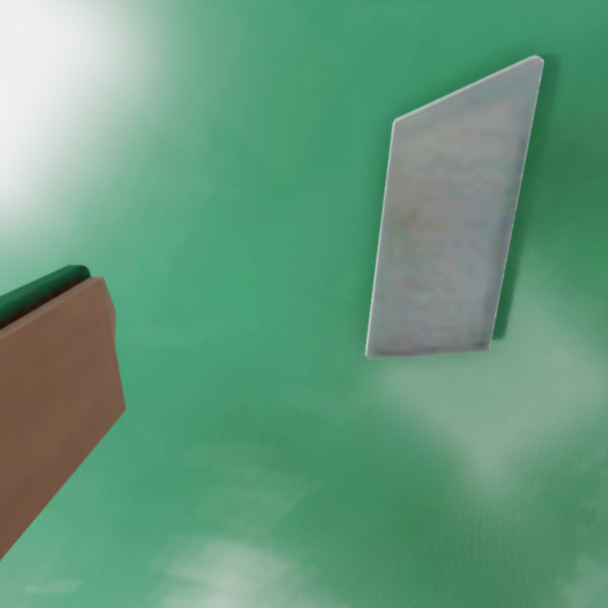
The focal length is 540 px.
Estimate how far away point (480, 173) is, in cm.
13.0
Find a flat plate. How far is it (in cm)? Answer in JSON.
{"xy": [484, 141], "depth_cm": 12.6}
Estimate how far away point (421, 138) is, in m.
0.126
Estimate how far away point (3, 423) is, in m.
0.062
